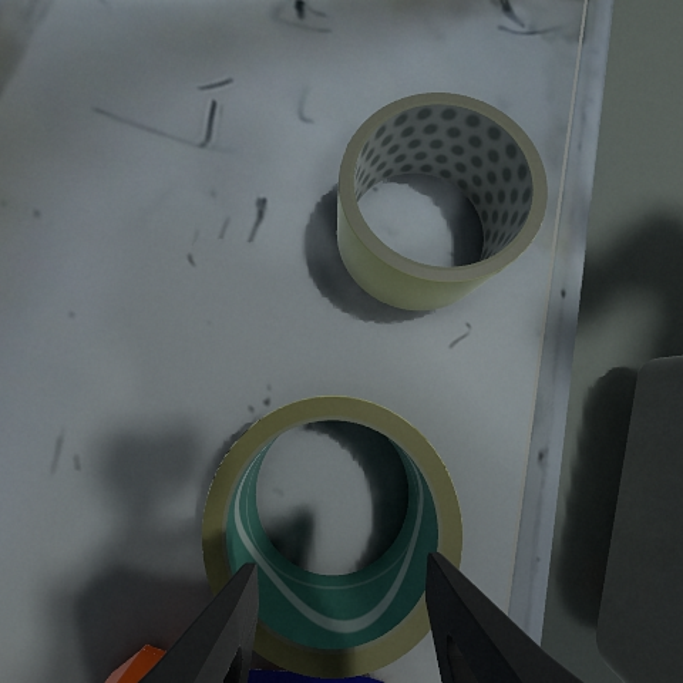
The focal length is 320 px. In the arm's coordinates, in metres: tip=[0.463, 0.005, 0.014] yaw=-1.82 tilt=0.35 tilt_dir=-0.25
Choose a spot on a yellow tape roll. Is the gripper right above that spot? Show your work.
Yellow tape roll: pixel (312, 622)
Going straight down, the gripper lands at: (337, 486)
Gap right in the picture: about -0.010 m
Gap up in the picture: about -0.040 m
Picture right, in the arm's axes = (cos(yaw), sin(yaw)) = (cos(-1.82), sin(-1.82)) = (-0.247, -0.969)
Picture up, in the arm's axes = (-sin(yaw), cos(yaw)) = (0.969, -0.247)
Move = gap right * picture right + gap up * picture up = -0.010 * (-0.247, -0.969) + (-0.040) * (0.969, -0.247) = (-0.036, 0.020) m
New position = tip + move = (0.463, 0.005) + (-0.036, 0.020) = (0.427, 0.025) m
Distance to move = sqrt((-0.036)^2 + 0.020^2) = 0.041 m
Lined up (within 0.02 m)? 0.041 >= 0.02, so no
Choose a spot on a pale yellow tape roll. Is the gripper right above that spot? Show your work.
Pale yellow tape roll: pixel (474, 143)
Going straight down, the gripper lands at: (337, 486)
Gap right in the picture: about 0.067 m
Gap up in the picture: about 0.166 m
Picture right, in the arm's axes = (cos(yaw), sin(yaw)) = (cos(-1.82), sin(-1.82)) = (-0.247, -0.969)
Picture up, in the arm's axes = (-sin(yaw), cos(yaw)) = (0.969, -0.247)
Move = gap right * picture right + gap up * picture up = 0.067 * (-0.247, -0.969) + 0.166 * (0.969, -0.247) = (0.144, -0.106) m
New position = tip + move = (0.463, 0.005) + (0.144, -0.106) = (0.607, -0.101) m
Distance to move = sqrt(0.144^2 + (-0.106)^2) = 0.179 m
Lined up (within 0.02 m)? 0.179 >= 0.02, so no
